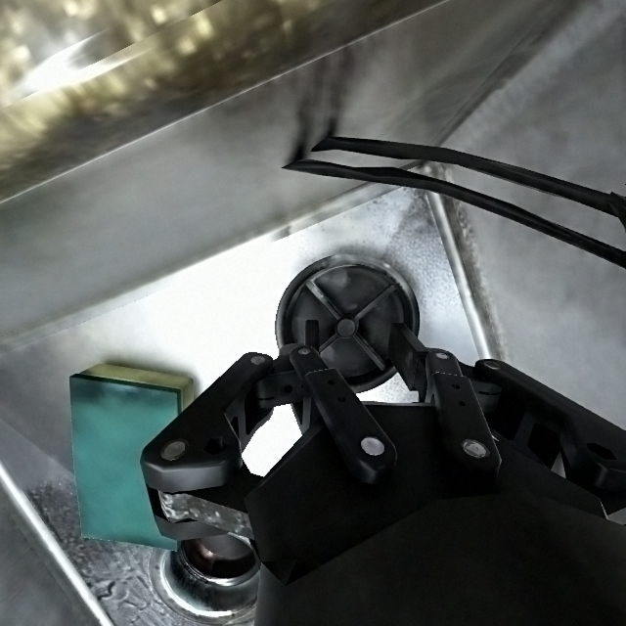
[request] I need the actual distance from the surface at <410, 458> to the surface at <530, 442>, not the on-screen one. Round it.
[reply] around 6 centimetres
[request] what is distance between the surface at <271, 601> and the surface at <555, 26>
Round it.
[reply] around 15 centimetres
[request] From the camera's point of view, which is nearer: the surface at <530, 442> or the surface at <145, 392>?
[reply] the surface at <530, 442>
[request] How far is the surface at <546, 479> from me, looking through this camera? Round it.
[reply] around 7 centimetres
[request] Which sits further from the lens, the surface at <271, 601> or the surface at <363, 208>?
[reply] the surface at <363, 208>
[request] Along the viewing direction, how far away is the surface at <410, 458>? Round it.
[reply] around 8 centimetres
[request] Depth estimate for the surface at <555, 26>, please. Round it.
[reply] around 8 centimetres
